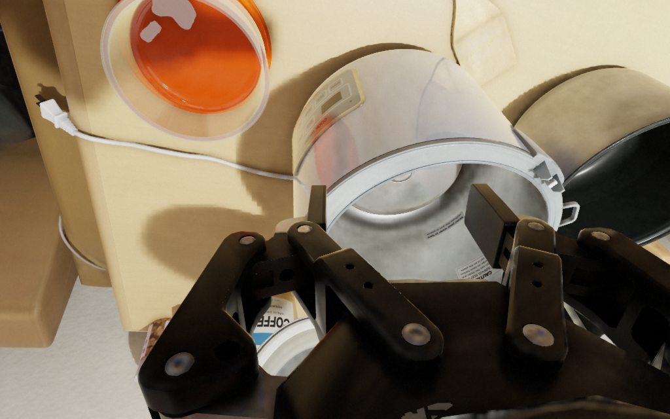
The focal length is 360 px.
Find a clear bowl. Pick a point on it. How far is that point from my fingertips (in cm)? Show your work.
Where the fingertips would meet: pixel (395, 197), depth ≈ 17.2 cm
Clear bowl: pixel (198, 61), depth ≈ 39.1 cm
Ahead = object depth − fingertip depth = 39.1 − 17.2 = 21.9 cm
Right of the fingertips ≈ -17.8 cm
Down from the fingertips ≈ -15.6 cm
Straight-line distance = √(ahead² + right² + down²) = √(21.9² + (-17.8)² + (-15.6)²) = 32.2 cm
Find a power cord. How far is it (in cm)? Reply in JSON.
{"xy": [58, 120], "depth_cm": 43.8}
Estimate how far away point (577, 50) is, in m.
0.44
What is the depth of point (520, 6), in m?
0.40
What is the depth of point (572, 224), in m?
0.55
